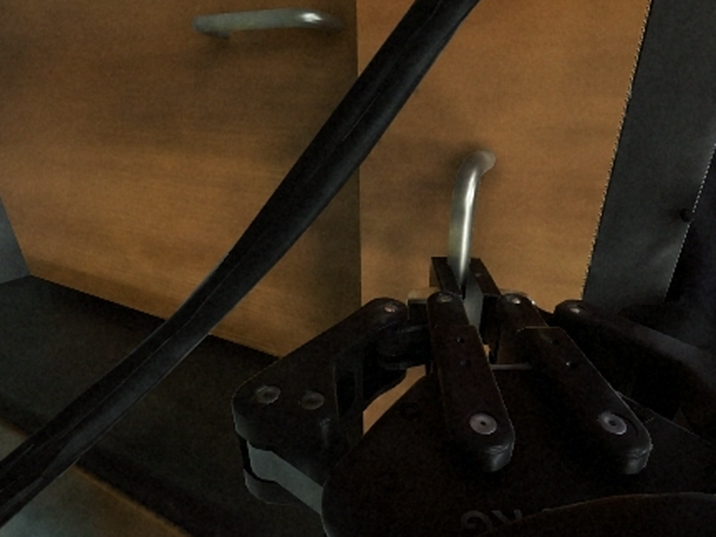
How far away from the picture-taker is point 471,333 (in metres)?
0.10

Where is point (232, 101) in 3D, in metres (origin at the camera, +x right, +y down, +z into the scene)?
(-0.096, -0.132, 0.318)

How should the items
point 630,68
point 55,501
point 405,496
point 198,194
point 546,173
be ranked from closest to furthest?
point 405,496 < point 630,68 < point 546,173 < point 55,501 < point 198,194

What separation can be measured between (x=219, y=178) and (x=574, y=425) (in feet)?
1.13

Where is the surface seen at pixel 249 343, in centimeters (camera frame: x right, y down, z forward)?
(-11.1, 7.9, 42.3)

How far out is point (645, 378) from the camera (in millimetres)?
106

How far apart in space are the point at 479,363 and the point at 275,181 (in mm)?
273

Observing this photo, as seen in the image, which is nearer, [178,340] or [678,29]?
[178,340]

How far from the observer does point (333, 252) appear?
32.2 cm

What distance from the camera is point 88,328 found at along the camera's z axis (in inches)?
21.10

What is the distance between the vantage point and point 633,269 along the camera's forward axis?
0.19 metres

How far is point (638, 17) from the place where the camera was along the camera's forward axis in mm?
124

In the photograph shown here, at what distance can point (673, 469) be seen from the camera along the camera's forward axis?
0.07 meters

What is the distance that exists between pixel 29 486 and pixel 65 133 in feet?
1.59

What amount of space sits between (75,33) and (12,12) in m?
0.09

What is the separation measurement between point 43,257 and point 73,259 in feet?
0.25

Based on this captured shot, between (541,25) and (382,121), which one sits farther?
(541,25)

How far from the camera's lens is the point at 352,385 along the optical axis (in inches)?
4.27

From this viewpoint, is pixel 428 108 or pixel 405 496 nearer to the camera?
pixel 405 496

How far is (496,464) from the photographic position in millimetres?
66

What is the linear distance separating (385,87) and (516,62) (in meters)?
0.12

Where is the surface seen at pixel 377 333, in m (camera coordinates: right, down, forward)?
(0.006, 0.019, 0.110)

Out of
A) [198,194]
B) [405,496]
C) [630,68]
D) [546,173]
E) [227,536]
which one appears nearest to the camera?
[405,496]
